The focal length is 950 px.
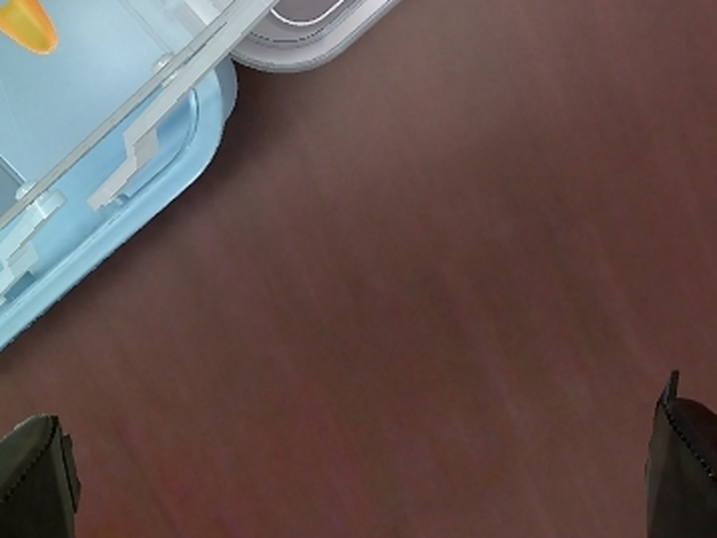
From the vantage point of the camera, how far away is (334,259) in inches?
11.72

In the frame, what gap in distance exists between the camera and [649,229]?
0.951 feet

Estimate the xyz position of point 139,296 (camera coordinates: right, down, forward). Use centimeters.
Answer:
(-6.9, 0.8, 30.4)

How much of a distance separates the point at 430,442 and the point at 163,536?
0.315 ft

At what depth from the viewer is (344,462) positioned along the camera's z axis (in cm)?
31.6

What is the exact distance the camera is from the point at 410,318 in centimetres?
30.2

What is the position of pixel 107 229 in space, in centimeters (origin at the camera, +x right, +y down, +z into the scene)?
(-6.1, -1.0, 23.4)

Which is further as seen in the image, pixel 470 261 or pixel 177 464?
pixel 177 464

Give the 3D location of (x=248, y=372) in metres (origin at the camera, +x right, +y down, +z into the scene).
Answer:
(-0.035, 0.033, 0.310)

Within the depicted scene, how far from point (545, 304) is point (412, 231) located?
1.87 inches

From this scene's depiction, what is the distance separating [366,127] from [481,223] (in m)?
0.046

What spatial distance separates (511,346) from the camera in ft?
0.992

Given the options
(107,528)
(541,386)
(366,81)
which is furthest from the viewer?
(107,528)

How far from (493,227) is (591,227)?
0.099 feet

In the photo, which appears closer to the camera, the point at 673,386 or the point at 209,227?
the point at 673,386

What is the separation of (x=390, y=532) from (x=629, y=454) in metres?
0.083

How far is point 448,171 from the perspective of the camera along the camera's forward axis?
11.35 inches

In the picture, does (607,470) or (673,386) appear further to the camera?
(607,470)

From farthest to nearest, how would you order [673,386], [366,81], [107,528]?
[107,528], [366,81], [673,386]

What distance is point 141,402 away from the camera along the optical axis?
31.4 cm

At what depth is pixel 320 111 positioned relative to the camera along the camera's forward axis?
0.936 feet

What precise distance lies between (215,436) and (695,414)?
9.45 inches

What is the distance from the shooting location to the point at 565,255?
0.294 m
